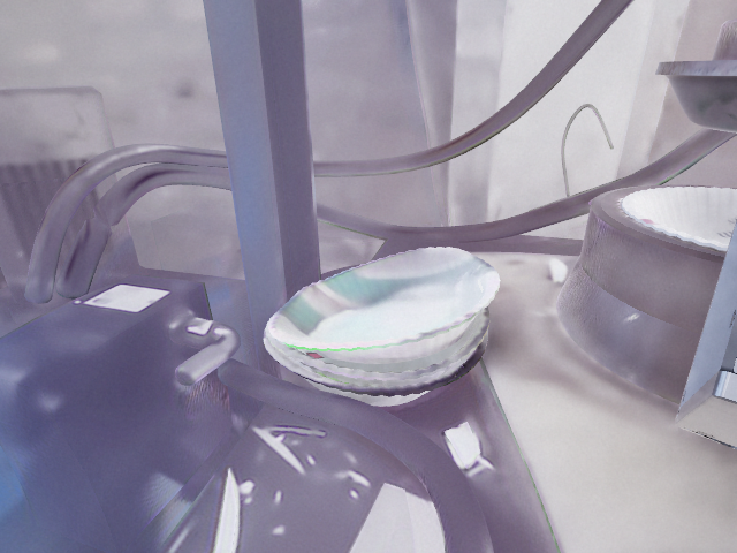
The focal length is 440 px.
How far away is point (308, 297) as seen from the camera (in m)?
0.373

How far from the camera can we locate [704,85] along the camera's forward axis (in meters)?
0.244

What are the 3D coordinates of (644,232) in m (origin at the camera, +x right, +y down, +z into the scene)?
(0.172, -0.028, 0.272)

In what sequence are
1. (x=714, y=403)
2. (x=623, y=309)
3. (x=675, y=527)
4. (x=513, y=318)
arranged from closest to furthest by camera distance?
1. (x=714, y=403)
2. (x=675, y=527)
3. (x=623, y=309)
4. (x=513, y=318)

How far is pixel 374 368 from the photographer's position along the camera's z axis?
1.053ft

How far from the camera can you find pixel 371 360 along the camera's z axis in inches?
10.83

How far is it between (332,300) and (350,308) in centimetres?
1.8

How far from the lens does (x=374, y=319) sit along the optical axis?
348 millimetres

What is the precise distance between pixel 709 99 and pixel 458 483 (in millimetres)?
250

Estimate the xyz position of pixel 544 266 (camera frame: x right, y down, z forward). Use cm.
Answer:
(17.5, -1.0, 43.6)

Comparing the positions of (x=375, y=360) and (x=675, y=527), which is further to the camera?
(x=375, y=360)

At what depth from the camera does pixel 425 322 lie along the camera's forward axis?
325 millimetres

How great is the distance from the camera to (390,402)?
0.285m

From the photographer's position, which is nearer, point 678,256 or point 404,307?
point 678,256

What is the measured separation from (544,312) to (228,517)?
0.883ft

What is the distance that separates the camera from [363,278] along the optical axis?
0.402 m

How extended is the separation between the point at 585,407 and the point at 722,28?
23.9 centimetres

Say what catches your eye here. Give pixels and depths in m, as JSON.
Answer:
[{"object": "white paper offcut", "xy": [229, 498], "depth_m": 0.239}, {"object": "white pressed plate", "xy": [697, 212], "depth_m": 0.351}, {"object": "hose", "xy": [454, 486], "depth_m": 0.187}]
